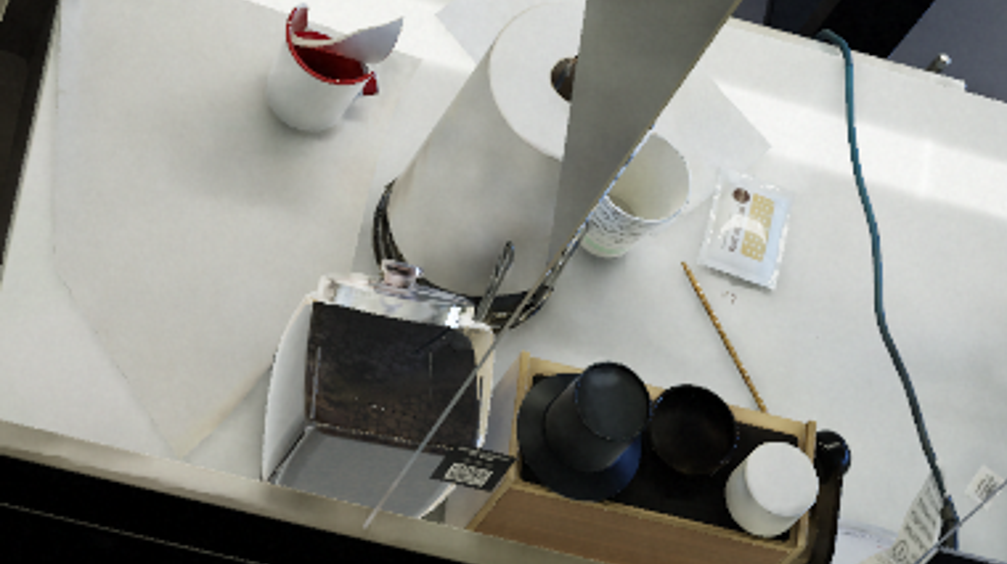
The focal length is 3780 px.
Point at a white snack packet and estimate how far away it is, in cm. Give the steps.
Location: (732, 239)
Edge pixels: (710, 216), (784, 235)
Size in the image = sqrt((784 - 710)**2 + (235 - 216)**2) = 76 px
Physical size ~ 6.9 cm
Distance = focal length * physical size / size in the image = 3780 * 6.9 / 76 = 343.2 cm
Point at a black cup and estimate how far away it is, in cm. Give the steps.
Location: (589, 419)
Edge pixels: (562, 497), (598, 363)
Size in the image = sqrt((598 - 562)**2 + (497 - 363)**2) = 139 px
Physical size ~ 11.6 cm
Distance = focal length * physical size / size in the image = 3780 * 11.6 / 139 = 315.5 cm
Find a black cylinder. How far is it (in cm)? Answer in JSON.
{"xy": [679, 435], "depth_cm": 304.9}
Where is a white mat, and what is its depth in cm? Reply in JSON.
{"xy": [176, 258], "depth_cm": 317.9}
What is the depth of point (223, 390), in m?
3.147
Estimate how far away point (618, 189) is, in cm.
332.5
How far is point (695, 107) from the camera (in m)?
3.405
